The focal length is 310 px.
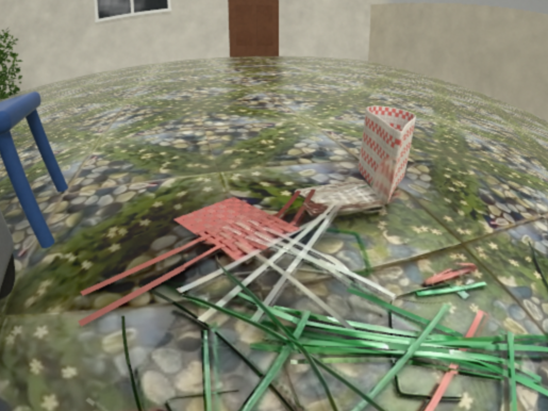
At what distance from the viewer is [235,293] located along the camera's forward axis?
400 millimetres

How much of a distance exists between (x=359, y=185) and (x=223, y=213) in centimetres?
32.1

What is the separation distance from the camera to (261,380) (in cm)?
29.2

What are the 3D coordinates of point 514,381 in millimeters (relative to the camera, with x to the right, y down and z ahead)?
(312, 215, 259)

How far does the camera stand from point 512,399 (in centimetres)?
23.8

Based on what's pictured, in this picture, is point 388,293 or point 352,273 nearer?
point 388,293

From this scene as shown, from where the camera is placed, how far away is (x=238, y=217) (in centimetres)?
56.5

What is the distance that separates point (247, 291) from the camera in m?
0.40

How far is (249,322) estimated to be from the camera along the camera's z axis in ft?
1.17

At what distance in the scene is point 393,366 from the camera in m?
0.30

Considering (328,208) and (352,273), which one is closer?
(352,273)

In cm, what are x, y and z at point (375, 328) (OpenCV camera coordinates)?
(13.1, 15.4, 35.5)

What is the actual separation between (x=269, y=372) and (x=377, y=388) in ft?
0.40

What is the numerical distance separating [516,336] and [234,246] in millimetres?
471

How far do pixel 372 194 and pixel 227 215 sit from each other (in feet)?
1.06

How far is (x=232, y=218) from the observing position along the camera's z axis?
22.01 inches

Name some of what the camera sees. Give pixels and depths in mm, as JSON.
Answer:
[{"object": "green strip", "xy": [512, 375], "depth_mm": 267}]

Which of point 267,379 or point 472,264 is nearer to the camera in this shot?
point 267,379
